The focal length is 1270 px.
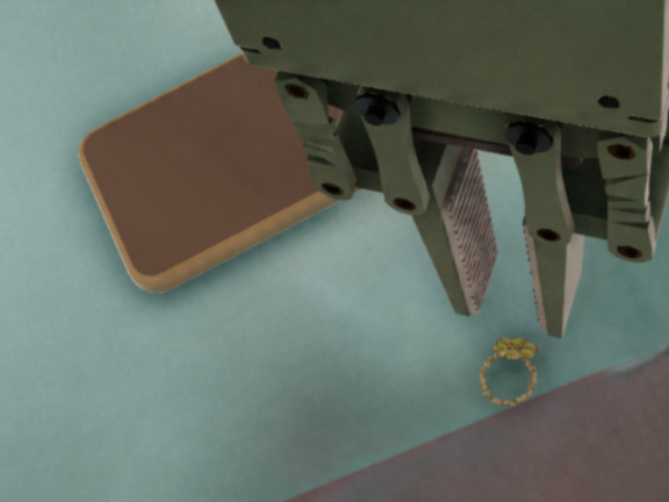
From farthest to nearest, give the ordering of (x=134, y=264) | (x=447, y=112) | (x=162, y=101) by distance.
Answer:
(x=162, y=101) > (x=134, y=264) > (x=447, y=112)

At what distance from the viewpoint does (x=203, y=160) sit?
46.6 cm

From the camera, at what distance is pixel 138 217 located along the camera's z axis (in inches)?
18.14

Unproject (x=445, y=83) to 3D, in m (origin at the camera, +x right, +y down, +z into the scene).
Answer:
(0.023, -0.034, 0.259)

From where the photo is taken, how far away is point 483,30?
9.36 inches

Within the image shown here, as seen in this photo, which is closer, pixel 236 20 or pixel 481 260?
pixel 236 20

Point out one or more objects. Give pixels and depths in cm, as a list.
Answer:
- gold ring (517, 344): 41.1 cm

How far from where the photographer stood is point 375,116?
11.07 inches

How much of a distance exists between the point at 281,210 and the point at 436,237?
113 mm

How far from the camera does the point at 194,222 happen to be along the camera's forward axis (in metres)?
0.455

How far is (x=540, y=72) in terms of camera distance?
244mm

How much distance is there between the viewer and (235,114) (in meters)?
0.473

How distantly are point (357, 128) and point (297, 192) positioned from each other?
0.122m

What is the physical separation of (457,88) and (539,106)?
1.7 cm

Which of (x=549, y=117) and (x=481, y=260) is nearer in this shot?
(x=549, y=117)

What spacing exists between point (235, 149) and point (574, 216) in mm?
185

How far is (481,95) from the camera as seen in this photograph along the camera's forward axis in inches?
10.18

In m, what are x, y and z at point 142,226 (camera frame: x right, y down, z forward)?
(-0.069, -0.009, 0.459)
